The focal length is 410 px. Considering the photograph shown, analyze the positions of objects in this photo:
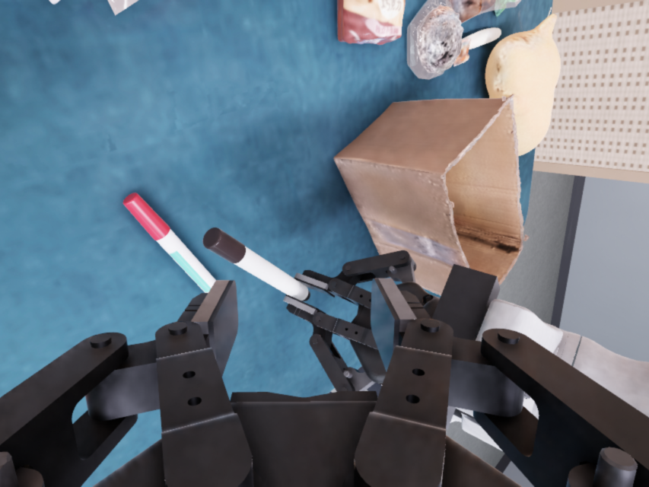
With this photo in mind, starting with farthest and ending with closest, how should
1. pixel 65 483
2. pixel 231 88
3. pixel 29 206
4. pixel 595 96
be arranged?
pixel 595 96 > pixel 231 88 > pixel 29 206 > pixel 65 483

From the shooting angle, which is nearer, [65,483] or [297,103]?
[65,483]

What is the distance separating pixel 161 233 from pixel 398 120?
0.32m

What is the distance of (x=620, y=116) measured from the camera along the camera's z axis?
1148 mm

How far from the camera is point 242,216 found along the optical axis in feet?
1.40

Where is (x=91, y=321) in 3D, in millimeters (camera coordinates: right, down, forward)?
(-203, 68, 343)

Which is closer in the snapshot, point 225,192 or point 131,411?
point 131,411

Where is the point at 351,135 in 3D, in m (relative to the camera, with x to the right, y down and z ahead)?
(0.034, -0.136, 0.511)

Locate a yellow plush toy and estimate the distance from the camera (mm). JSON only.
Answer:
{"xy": [515, 59], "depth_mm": 613}

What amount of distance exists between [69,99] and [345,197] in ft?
1.08

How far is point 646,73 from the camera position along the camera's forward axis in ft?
3.48

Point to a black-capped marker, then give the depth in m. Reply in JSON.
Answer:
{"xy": [262, 272], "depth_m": 0.323}

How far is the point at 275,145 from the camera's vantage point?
43.3 centimetres

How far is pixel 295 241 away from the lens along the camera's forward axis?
0.49 metres

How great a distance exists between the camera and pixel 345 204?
53.6 centimetres

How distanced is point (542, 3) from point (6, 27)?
862 mm

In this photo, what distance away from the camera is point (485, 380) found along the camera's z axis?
105 millimetres

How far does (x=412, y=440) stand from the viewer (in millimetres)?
61

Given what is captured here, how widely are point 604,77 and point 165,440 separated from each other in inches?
54.90

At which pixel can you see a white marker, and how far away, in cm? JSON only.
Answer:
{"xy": [188, 259], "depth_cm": 37.5}
